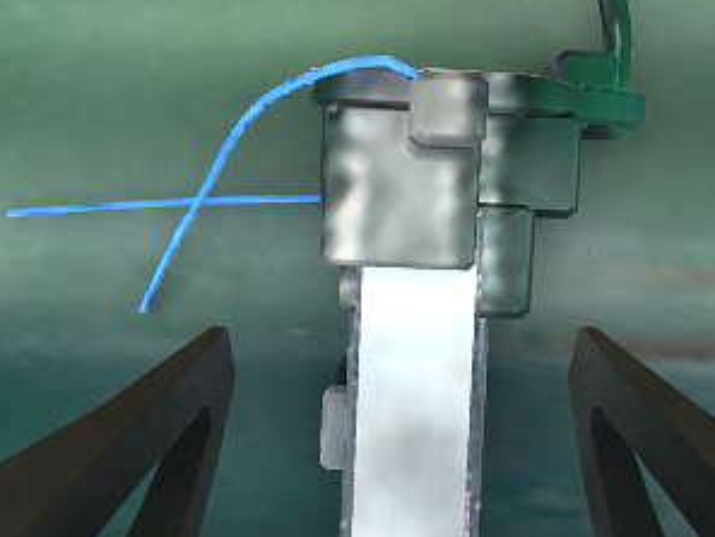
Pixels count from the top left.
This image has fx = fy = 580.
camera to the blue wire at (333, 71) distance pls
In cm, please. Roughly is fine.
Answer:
11
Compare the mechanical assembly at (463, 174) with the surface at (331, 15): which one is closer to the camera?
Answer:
mechanical assembly at (463, 174)
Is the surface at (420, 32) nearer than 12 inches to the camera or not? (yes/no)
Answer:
yes
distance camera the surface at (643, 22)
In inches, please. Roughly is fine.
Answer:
6
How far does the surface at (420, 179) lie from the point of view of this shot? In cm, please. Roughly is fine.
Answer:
12
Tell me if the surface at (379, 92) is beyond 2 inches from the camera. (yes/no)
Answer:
yes
